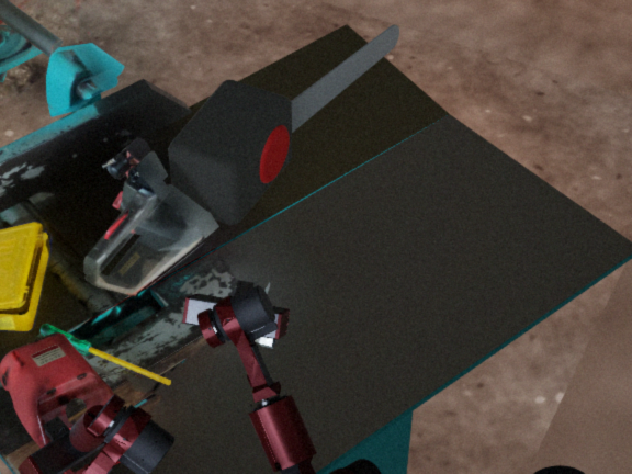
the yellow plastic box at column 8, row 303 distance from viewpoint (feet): 7.3
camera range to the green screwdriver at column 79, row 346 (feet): 7.2
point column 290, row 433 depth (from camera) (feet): 6.3
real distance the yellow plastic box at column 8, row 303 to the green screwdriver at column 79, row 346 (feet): 0.5
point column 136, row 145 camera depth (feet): 7.9
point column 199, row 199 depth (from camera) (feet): 8.0
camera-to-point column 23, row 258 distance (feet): 7.5
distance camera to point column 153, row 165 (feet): 7.7
